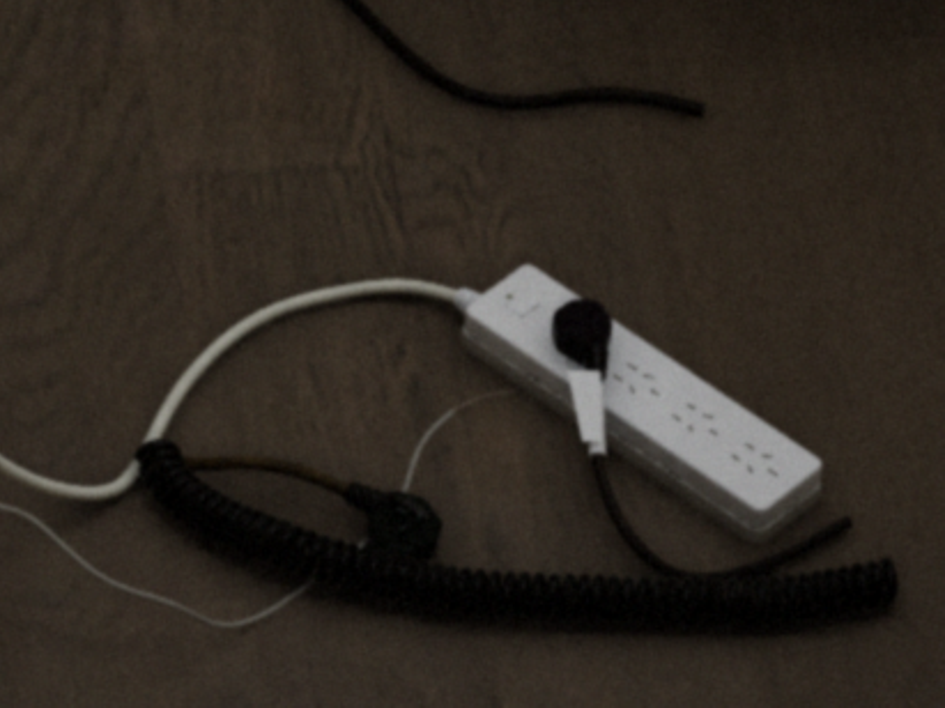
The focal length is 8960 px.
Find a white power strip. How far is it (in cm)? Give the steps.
Position in the image: (667, 398)
Opposite edges: (664, 484), (725, 395)
Size in pixels = √((725 − 664)² + (484 − 395)²) = 108 px
Actual size ≈ 6.1 cm
Distance = focal length × actual size / size in pixels = 8960 × 6.1 / 108 = 506.1 cm
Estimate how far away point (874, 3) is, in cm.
512.1
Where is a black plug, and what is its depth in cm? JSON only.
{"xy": [575, 327], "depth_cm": 485.8}
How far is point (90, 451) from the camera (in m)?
4.853
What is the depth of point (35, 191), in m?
5.001
